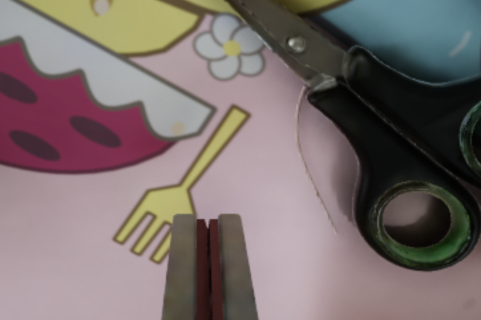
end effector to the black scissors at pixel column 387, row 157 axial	2 cm
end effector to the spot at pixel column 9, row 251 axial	3 cm
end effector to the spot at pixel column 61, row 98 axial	4 cm
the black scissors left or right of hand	right
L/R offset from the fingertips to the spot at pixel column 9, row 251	left by 6 cm
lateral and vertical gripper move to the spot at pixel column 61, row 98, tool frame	left by 4 cm; up by 2 cm
